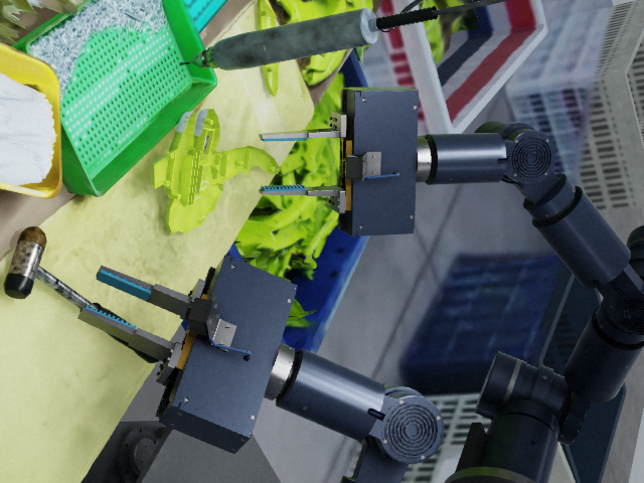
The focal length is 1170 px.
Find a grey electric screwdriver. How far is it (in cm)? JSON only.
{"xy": [345, 27], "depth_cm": 102.8}
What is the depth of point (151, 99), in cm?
117.9
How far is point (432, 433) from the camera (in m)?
1.08
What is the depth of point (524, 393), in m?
1.71
